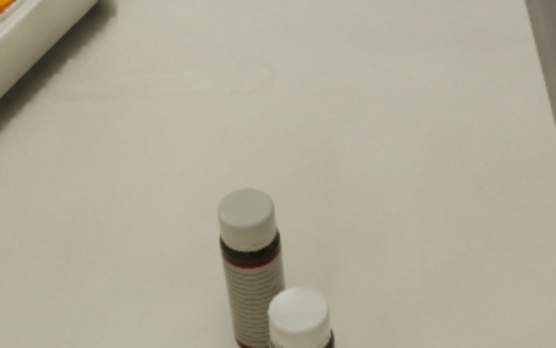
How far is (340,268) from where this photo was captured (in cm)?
53.5

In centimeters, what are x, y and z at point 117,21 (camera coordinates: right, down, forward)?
(-9.1, -8.6, 68.2)

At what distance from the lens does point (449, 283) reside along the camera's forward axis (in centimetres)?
52.3

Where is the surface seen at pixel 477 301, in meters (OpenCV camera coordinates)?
(0.088, 0.056, 0.515)

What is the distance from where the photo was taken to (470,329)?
50.4 cm

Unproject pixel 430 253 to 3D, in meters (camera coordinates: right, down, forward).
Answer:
(0.070, 0.037, 0.537)

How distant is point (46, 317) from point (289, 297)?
0.494 ft

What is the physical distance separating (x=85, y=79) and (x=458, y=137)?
20.3 centimetres

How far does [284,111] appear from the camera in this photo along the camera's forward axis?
2.021 ft

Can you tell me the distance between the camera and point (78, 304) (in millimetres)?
530

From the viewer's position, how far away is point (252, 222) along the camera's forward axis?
44.8cm

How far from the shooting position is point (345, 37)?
65.8 cm

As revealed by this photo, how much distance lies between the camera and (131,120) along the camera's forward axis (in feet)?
2.030

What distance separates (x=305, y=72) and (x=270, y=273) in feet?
0.643

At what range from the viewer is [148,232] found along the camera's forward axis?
1.836 ft
